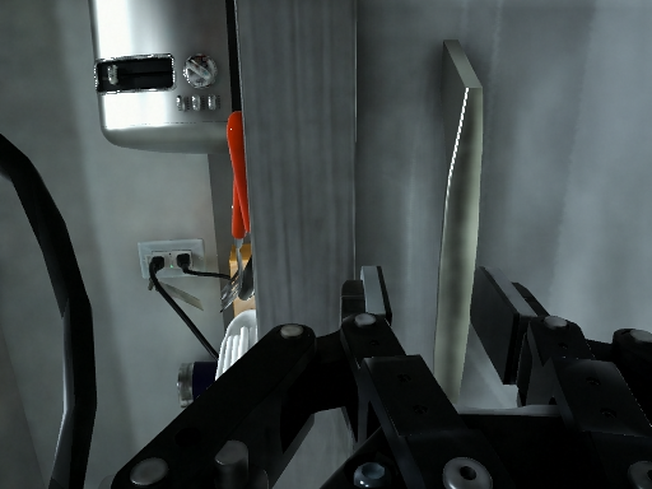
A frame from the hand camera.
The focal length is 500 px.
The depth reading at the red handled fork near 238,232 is 32.9 centimeters.
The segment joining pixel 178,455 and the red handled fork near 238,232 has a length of 25.4 centimeters.
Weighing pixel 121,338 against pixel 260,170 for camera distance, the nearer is pixel 260,170.
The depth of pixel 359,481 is 8.0 centimeters.
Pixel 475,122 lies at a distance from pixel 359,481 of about 13.4 centimeters.
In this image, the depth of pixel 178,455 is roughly 8.1 centimeters.
